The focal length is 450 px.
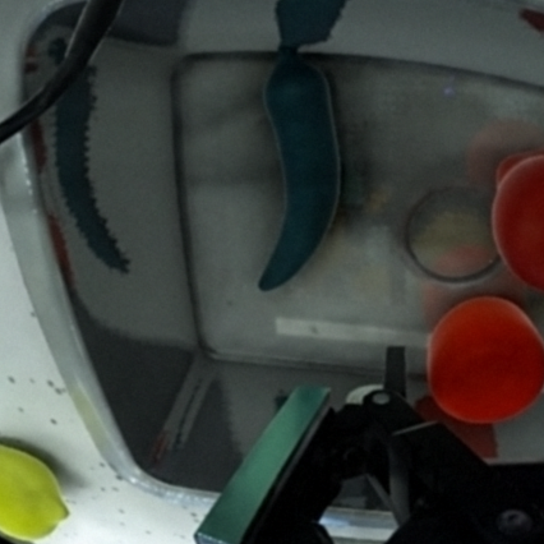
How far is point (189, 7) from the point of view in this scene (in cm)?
9.0

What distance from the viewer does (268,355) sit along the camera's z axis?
0.203 meters

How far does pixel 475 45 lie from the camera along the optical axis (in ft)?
0.308

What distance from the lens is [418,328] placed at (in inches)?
7.00

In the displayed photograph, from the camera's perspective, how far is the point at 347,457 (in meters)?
0.116

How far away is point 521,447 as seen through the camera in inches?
6.11

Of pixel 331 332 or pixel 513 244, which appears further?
pixel 331 332

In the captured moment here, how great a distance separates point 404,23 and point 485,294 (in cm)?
11.3

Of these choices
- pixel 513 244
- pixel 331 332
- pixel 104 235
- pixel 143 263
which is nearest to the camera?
pixel 513 244

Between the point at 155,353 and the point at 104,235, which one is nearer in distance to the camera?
the point at 104,235

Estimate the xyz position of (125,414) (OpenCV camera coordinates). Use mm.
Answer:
(-54, 47, 150)

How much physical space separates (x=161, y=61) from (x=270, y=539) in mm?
138

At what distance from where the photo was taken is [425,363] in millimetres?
186

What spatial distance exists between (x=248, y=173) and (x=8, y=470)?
0.485 feet

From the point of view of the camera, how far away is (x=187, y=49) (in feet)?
0.442

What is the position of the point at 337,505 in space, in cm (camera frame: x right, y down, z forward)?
(2.1, 8.4, 14.7)

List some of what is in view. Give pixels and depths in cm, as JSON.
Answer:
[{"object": "teal curved toy", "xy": [296, 141], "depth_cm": 13.3}, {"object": "red toy", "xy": [466, 344], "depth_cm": 13.8}, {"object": "yellow toy lemon", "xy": [31, 506], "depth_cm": 14.8}]

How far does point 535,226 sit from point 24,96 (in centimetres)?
12.7
